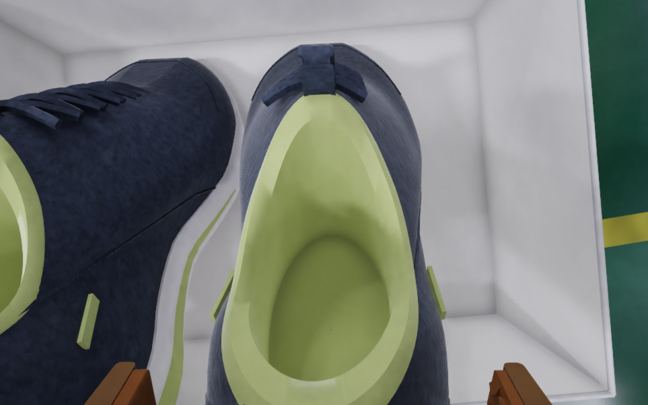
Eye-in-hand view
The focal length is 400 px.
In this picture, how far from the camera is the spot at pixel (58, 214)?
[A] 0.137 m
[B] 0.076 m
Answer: A
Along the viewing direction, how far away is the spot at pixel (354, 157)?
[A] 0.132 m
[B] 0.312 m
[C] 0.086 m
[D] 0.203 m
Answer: A
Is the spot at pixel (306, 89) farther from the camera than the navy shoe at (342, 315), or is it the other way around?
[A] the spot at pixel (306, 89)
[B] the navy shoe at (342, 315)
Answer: B
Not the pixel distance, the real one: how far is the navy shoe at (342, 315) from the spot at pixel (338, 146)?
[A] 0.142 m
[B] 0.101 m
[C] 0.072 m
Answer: C
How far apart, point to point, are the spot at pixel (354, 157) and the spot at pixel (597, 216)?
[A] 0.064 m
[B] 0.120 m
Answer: B
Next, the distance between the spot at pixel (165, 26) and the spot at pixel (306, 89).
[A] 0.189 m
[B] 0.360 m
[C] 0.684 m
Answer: A
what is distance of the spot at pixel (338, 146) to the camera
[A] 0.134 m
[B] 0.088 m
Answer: A
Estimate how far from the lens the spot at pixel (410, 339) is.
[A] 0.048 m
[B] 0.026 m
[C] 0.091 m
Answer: C
